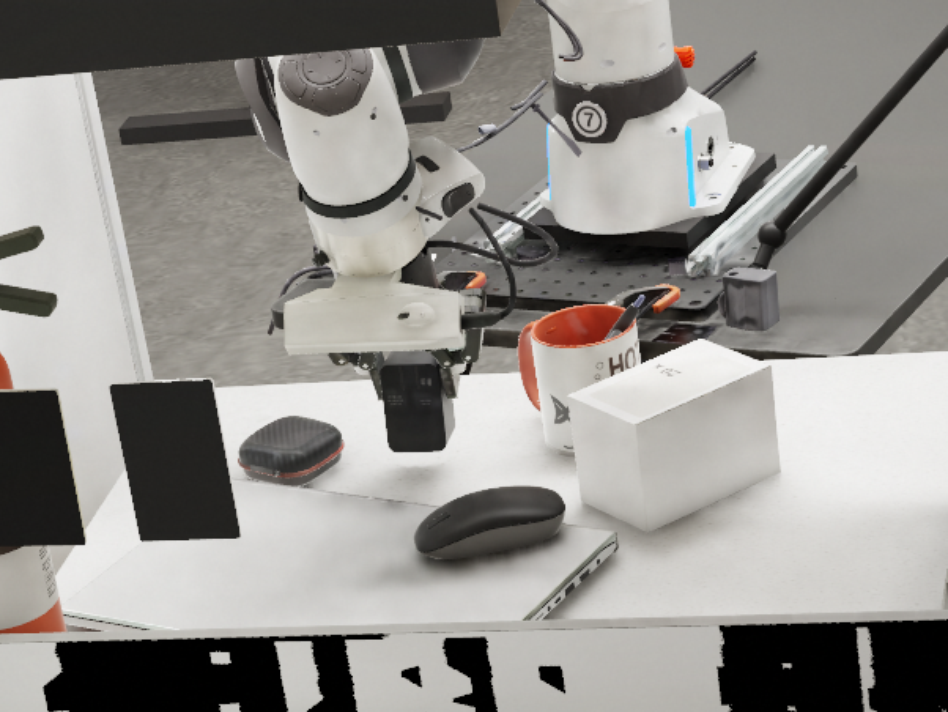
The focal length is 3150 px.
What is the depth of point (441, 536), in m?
2.325
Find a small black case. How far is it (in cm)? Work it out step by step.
Position in the image: (287, 448)
Edge pixels: (241, 444), (341, 456)
Apparent size = √((341 − 241)² + (456 − 444)²) = 101 px
Real size ≈ 8.2 cm
Distance = focal length × real size ÷ apparent size = 3150 × 8.2 ÷ 101 = 255.7 cm
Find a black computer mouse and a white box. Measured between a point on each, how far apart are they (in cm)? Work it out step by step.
Black computer mouse: at (457, 522), depth ≈ 232.7 cm
White box: at (671, 446), depth ≈ 233.8 cm
Gap across the image ≈ 17.0 cm
Depth gap = 233.8 − 232.7 = 1.1 cm
Distance = √(gap across the image² + depth gap²) = √(17.0² + 1.1²) = 17.0 cm
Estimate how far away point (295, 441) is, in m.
2.540
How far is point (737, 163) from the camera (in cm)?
299.9
